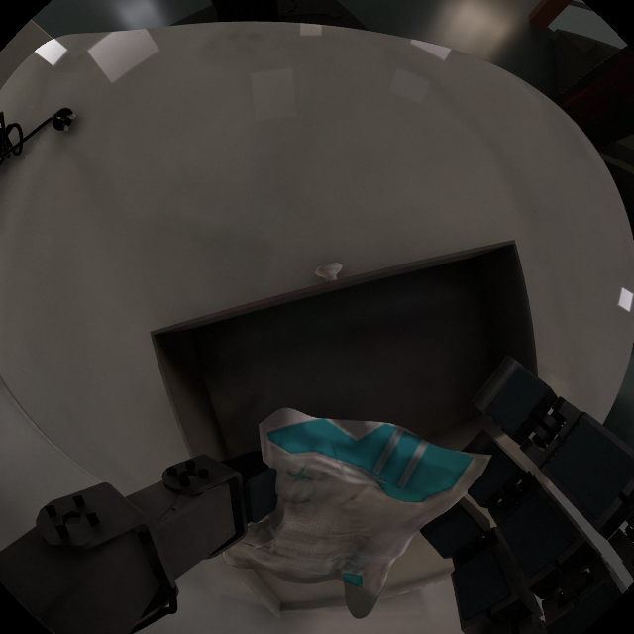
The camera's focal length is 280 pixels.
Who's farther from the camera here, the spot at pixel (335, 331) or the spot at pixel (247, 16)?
The spot at pixel (247, 16) is the farther one.
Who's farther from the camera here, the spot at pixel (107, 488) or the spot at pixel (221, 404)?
The spot at pixel (221, 404) is the farther one.
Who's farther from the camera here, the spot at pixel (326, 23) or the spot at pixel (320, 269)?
The spot at pixel (326, 23) is the farther one.
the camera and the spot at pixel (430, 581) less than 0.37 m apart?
Yes
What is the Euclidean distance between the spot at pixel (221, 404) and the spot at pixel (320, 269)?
About 0.129 m.
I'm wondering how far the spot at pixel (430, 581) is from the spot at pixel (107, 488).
I get 0.256 m.
